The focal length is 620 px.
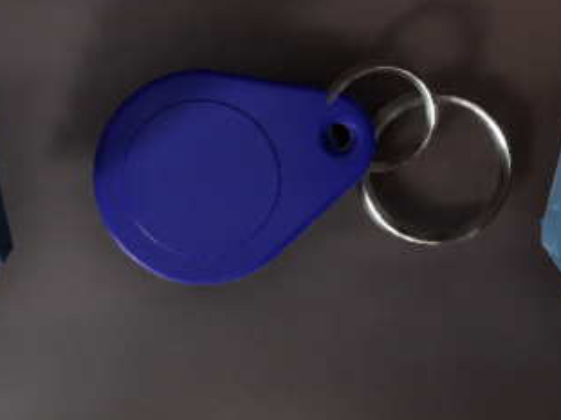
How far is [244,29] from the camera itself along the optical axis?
88 mm

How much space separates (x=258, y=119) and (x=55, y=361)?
0.157 ft

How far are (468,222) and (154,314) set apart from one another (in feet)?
0.160

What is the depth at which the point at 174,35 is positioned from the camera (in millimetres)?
88

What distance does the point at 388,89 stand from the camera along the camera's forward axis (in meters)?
0.090

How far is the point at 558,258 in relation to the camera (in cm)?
7.9

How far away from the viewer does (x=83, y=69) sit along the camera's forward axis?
8.8 cm

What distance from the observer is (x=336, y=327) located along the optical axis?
0.095 metres

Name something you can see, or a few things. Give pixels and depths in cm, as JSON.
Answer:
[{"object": "blue key fob", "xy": [206, 173], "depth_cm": 8.5}]

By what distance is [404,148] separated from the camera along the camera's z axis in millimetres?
91

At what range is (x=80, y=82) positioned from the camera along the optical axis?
0.088m

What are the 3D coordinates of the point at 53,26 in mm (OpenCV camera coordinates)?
(-33, -26, 87)

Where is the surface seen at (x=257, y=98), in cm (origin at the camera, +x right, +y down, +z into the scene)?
(-0.3, -1.5, 8.4)
